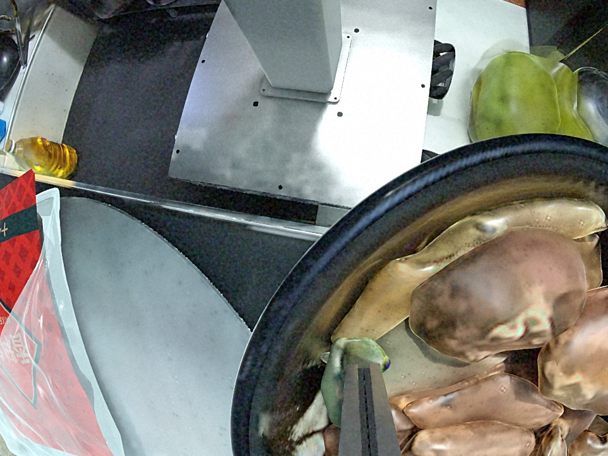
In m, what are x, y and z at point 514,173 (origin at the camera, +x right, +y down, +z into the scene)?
(0.084, -0.022, 0.108)

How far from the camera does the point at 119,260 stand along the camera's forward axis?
19.1cm

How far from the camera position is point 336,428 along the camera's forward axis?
15.8 centimetres

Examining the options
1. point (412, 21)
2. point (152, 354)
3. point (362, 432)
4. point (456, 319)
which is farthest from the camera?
point (412, 21)

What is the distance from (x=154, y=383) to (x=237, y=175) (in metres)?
0.532

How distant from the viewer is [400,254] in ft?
0.469

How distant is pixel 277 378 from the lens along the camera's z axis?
12.2cm

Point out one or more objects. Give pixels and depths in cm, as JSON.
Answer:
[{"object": "red plastic packet", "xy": [48, 327], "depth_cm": 15.1}, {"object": "meat slice", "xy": [511, 408], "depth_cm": 11.8}]

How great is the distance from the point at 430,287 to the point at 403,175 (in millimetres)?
43

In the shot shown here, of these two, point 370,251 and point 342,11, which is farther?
point 342,11

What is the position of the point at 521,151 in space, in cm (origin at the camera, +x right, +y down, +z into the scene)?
(8.5, -3.0, 10.4)

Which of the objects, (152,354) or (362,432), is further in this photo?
(152,354)

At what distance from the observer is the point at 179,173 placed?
0.694 m

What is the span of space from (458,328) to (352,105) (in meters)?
0.610

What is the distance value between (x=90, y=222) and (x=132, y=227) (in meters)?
0.041

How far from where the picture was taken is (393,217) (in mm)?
113

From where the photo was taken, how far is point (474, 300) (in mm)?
103

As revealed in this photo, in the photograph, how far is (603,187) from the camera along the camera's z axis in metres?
0.104
